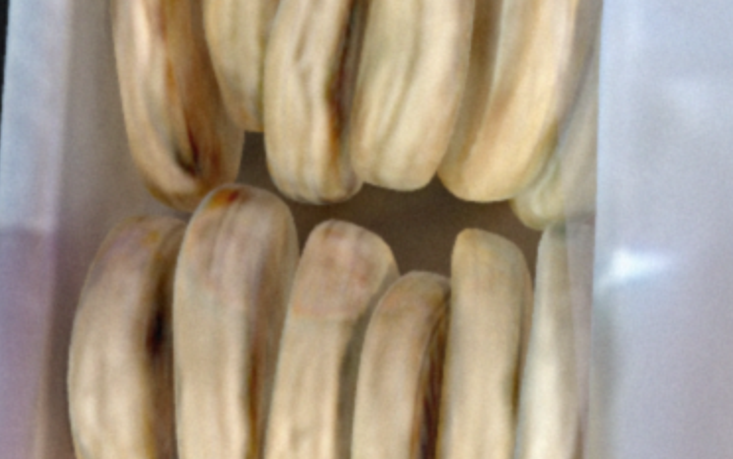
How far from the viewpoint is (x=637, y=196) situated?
0.264 metres

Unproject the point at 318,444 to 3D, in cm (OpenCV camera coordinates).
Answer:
(-1.2, 5.5, 28.8)

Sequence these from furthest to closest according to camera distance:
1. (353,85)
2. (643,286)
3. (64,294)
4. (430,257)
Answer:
(430,257) > (353,85) > (64,294) > (643,286)

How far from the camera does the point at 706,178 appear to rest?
0.263m

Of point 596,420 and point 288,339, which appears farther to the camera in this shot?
point 288,339

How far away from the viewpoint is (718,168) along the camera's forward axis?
0.862 feet

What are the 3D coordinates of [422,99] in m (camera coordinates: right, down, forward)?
(0.015, -0.035, 0.299)

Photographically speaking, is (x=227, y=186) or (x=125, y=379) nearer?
(x=125, y=379)

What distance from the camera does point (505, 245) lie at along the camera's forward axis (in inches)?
12.44

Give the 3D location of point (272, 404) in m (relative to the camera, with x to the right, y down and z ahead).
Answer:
(-0.024, 0.045, 0.290)

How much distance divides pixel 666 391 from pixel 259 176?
6.76 inches

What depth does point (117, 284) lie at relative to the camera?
28.2 cm

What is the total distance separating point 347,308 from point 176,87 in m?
0.073

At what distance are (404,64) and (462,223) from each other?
0.093 meters

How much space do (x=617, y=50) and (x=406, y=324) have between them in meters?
0.086

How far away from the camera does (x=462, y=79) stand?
298 mm

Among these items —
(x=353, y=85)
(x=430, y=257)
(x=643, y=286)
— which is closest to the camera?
(x=643, y=286)

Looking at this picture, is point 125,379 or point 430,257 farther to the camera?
point 430,257

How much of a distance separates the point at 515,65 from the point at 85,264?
12.3 cm

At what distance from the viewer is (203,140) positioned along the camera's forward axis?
31.7 cm

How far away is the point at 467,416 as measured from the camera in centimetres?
28.3

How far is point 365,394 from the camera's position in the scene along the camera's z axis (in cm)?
27.5

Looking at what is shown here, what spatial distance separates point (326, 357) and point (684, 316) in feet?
0.296
